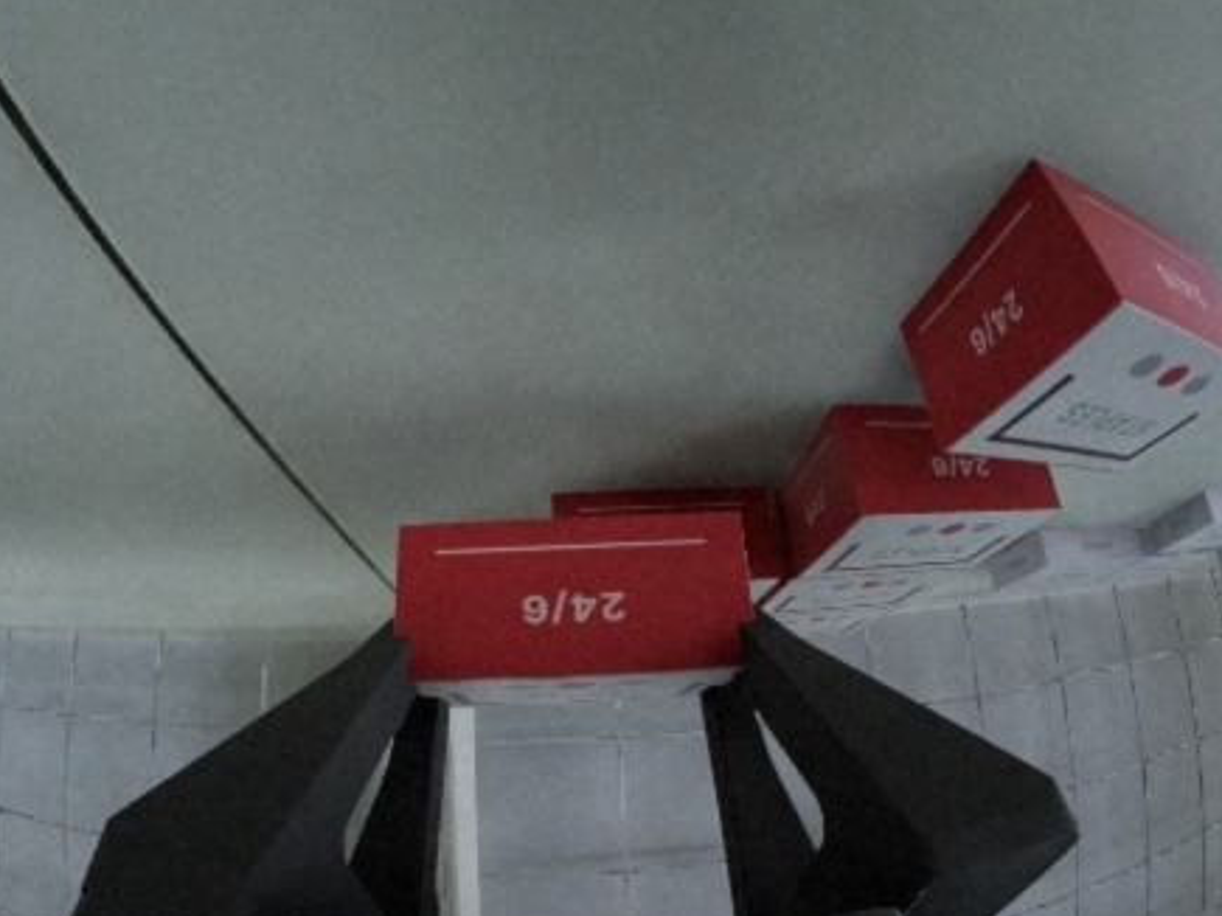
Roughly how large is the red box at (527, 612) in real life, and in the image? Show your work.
True size ≈ 5.3 cm
Endpoints: (393, 618), (752, 603)
Apparent size = √((752 − 393)² + (618 − 603)²) = 359 px
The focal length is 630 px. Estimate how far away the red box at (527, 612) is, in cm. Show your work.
Depth = focal length × true size / apparent size = 630 × 5.3 / 359 = 9.3 cm
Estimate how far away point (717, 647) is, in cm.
8.7
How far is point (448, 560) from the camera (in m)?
0.093
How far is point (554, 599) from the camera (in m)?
0.090
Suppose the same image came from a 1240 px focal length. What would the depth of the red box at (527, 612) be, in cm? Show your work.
Depth = focal length × true size / apparent size = 1240 × 5.3 / 359 = 18.3 cm
